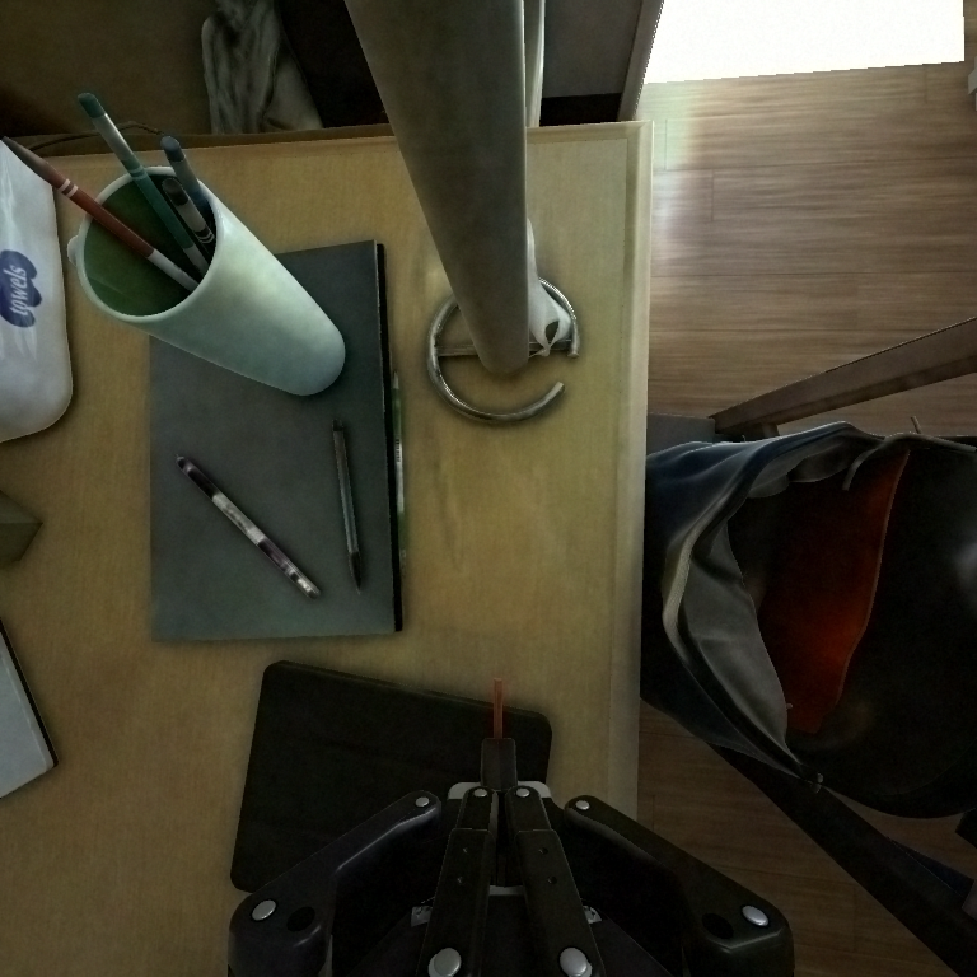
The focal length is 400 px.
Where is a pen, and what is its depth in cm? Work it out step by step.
Pixel: (356, 562)
Edges: (335, 419), (359, 593)
Apparent span = sqrt((359 - 335)^2 + (593 - 419)^2) = 176 px
Real span ≈ 14.8 cm
Depth = focal length * real span / apparent span = 400 * 14.8 / 176 = 33.6 cm
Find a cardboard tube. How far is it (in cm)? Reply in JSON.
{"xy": [442, 65], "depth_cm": 10.9}
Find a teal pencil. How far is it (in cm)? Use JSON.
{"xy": [127, 155], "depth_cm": 20.0}
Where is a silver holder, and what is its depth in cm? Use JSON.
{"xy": [442, 386], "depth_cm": 35.4}
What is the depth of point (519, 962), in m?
0.08
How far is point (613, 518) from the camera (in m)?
0.34
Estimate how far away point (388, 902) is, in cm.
11.8
